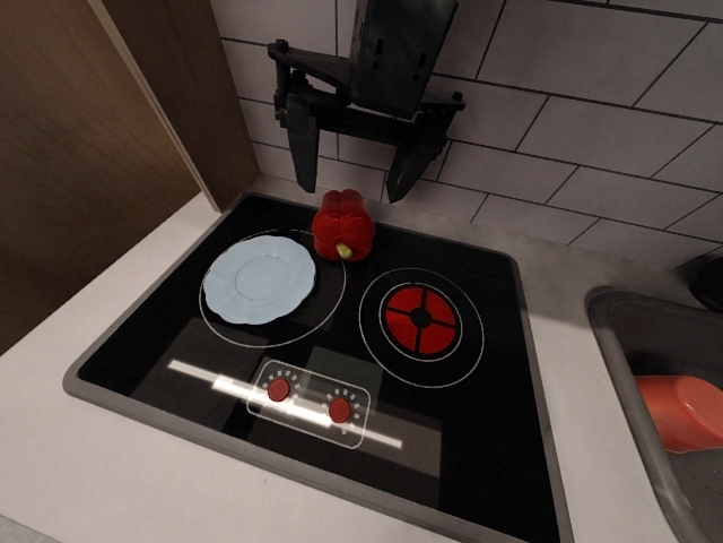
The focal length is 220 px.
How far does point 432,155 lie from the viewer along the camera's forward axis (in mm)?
130

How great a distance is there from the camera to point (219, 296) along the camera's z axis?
0.500 ft

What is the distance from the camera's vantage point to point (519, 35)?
12.9 centimetres

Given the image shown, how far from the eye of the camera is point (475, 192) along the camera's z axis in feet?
0.683

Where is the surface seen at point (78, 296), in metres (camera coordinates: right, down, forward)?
(-0.201, 0.018, 0.155)

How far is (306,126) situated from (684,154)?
0.252m

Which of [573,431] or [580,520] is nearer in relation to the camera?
[580,520]

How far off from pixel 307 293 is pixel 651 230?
300mm

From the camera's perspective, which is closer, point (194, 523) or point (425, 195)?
point (194, 523)

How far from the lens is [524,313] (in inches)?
6.64

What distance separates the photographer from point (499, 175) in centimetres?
19.1

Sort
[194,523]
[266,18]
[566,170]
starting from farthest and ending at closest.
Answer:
[566,170]
[266,18]
[194,523]

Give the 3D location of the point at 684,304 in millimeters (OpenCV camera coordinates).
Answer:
(270, 28, 184)

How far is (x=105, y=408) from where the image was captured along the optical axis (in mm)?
118

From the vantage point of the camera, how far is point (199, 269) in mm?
171

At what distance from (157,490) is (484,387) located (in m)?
0.178

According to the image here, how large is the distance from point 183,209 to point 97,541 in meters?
0.221
